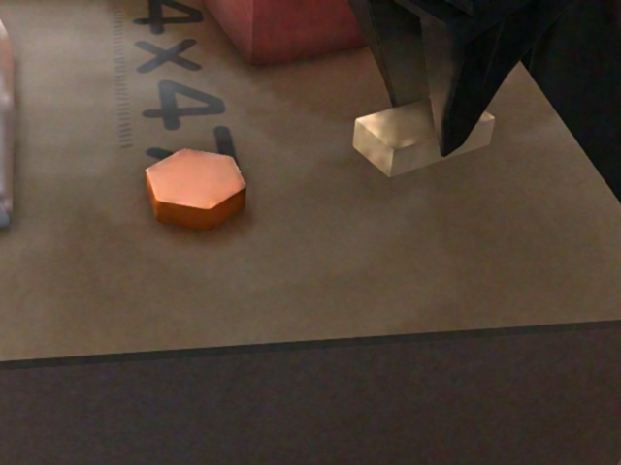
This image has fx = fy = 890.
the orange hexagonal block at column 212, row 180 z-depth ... 46.0 cm
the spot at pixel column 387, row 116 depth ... 39.6 cm
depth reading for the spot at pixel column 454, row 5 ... 32.0 cm
